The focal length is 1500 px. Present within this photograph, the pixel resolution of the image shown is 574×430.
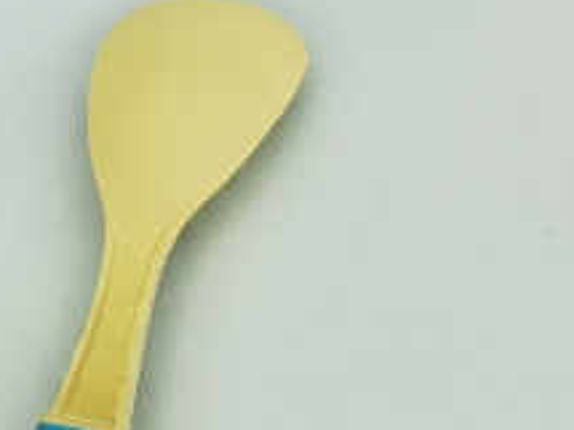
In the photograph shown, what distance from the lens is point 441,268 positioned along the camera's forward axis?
28.0 cm

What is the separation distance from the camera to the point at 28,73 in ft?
1.006

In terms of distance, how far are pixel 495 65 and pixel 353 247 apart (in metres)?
0.050

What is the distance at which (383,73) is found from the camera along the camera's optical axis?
302mm

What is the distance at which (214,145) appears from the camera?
0.280 m

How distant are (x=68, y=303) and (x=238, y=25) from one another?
66 mm

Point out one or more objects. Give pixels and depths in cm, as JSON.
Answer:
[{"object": "yellow utensil", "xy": [188, 73], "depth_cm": 28.7}]

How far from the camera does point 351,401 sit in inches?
10.57

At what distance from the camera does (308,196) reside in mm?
289

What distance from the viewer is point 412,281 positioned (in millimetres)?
279

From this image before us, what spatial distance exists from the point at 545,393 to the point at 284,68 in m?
0.082

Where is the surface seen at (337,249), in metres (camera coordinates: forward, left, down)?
(0.283, -0.010, 0.007)

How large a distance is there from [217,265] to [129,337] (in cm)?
2.6

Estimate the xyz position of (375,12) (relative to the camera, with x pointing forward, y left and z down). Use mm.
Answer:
(309, -18, -42)

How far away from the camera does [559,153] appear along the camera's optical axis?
0.953 feet
